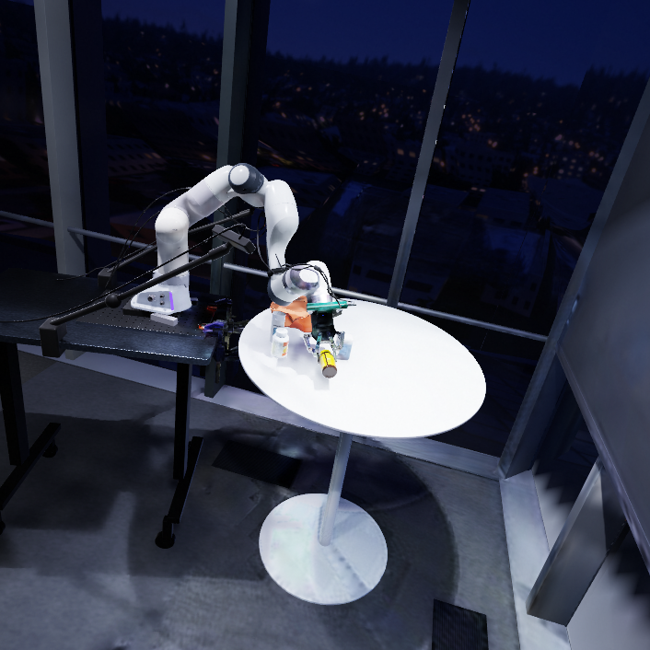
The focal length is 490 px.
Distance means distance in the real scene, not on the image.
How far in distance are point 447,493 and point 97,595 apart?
175.4 cm

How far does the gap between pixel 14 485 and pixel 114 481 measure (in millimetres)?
461

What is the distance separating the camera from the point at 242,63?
2406 millimetres

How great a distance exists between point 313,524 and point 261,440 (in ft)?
2.159

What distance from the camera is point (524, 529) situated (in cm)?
255.1

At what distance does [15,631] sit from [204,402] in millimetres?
1502

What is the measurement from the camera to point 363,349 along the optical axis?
183.8 centimetres

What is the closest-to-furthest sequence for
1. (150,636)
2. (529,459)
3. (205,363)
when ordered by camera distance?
(205,363), (150,636), (529,459)

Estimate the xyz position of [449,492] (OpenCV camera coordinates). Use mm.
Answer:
(696, 932, 2734)

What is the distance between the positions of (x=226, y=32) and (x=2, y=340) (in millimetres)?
1649

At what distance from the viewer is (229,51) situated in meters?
2.292

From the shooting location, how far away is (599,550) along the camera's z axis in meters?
1.902

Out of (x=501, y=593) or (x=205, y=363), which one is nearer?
(x=205, y=363)

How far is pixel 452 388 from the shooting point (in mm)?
1693

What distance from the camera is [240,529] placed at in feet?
7.596

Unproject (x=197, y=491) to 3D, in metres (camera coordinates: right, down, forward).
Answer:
(-0.638, 0.832, 2.483)

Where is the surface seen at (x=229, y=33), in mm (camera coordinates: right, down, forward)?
(-440, -1348, 2262)

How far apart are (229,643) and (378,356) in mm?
1209

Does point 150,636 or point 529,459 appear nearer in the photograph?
point 150,636

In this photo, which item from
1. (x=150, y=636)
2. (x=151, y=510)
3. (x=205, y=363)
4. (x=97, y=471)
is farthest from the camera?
(x=97, y=471)

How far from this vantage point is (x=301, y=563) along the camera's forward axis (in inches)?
86.06

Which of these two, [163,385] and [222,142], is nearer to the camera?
[222,142]

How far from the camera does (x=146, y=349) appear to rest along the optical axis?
1.715 m
